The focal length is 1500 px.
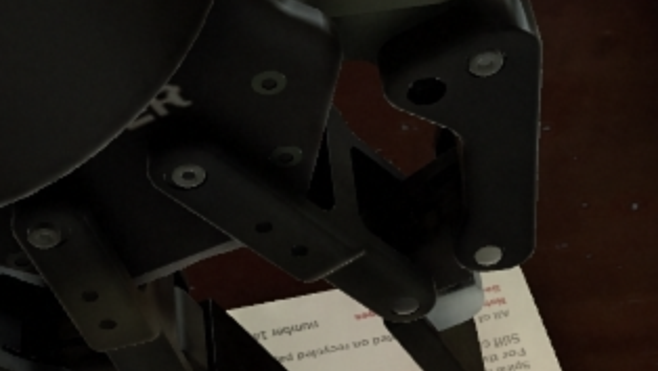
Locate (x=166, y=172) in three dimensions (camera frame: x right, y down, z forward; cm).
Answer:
(-2.5, -0.2, 22.8)

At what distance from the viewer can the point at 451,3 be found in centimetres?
22.4

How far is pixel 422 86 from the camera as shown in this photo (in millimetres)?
227

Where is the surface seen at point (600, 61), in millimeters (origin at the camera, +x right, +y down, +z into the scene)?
(93, -42, 522)

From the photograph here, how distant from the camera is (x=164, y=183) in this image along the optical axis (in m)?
0.229

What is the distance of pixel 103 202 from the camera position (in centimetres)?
24.1

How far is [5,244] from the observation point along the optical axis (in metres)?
0.247

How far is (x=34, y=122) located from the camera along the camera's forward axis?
190 millimetres

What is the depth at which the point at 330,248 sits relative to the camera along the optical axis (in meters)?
0.246

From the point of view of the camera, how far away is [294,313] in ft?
1.499

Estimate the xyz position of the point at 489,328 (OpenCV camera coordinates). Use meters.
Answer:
(0.048, 0.043, 0.456)

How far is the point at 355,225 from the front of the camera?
25.3 centimetres
